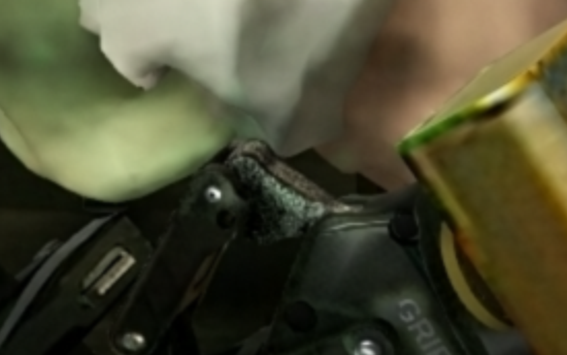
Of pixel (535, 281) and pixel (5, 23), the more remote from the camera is pixel (5, 23).
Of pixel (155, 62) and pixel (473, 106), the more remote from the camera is pixel (155, 62).
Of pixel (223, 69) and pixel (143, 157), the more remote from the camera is pixel (143, 157).
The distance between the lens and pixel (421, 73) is 35 centimetres.
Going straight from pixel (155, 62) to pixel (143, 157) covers 5 centimetres.
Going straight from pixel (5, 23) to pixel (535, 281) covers 21 centimetres.
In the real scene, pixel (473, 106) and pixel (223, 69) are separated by 16 centimetres, point to point.
